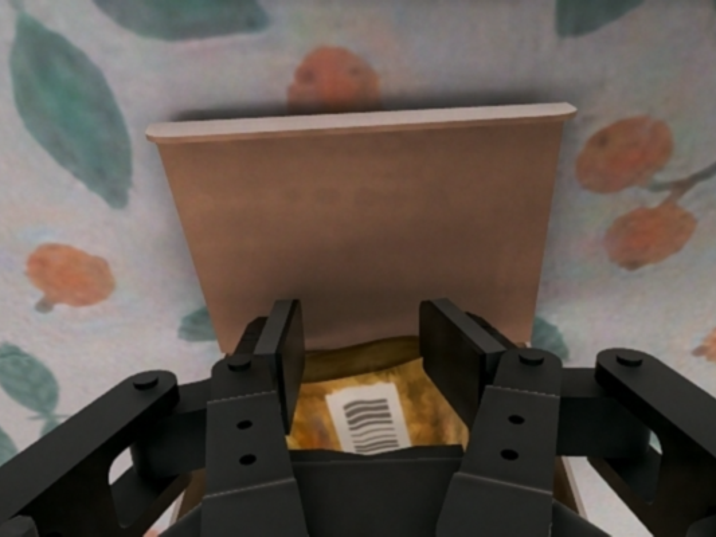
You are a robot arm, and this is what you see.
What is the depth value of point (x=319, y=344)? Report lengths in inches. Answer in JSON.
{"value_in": 6.9}
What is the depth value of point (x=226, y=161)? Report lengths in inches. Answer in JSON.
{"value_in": 5.4}
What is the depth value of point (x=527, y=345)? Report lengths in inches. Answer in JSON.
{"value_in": 6.9}
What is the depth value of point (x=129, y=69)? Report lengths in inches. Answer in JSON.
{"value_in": 5.1}
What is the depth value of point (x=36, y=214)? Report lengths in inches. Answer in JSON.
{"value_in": 6.0}
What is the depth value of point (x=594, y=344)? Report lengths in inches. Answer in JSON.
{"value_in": 7.4}
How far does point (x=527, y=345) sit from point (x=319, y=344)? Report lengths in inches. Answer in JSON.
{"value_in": 2.6}
